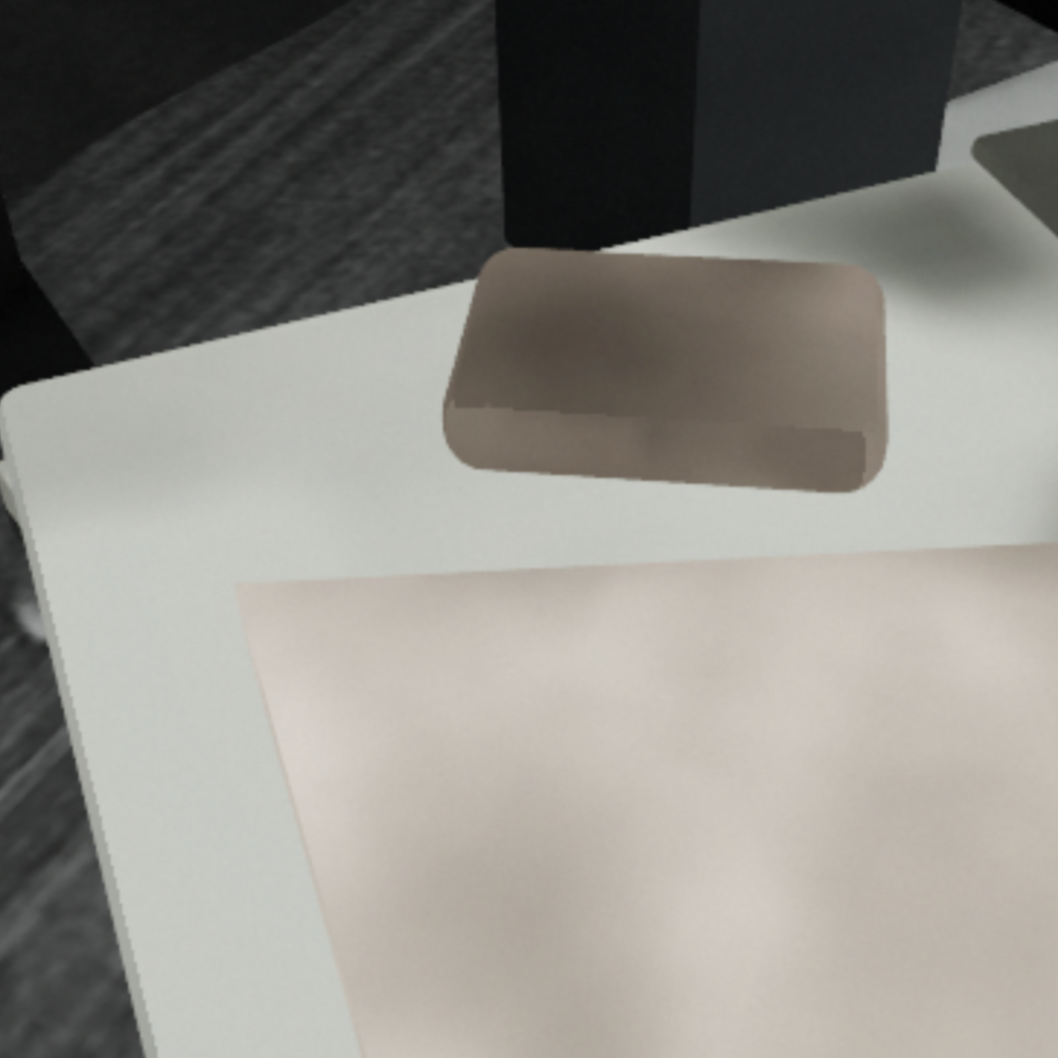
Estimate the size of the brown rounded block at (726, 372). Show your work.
Actual size ≈ 4.8 cm
Opposite edges: (455, 359), (885, 380)
Apparent size = √((885 - 455)² + (380 - 359)²) = 431 px
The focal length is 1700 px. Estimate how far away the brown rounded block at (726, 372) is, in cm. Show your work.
Distance from the camera = focal length · actual size / apparent size = 1700 · 4.8 / 431 = 18.9 cm
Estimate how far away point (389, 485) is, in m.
0.20
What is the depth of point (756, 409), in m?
0.18
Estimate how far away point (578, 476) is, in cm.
19.5
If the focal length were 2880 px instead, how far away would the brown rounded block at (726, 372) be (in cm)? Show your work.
Distance from the camera = focal length · actual size / apparent size = 2880 · 4.8 / 431 = 32.1 cm
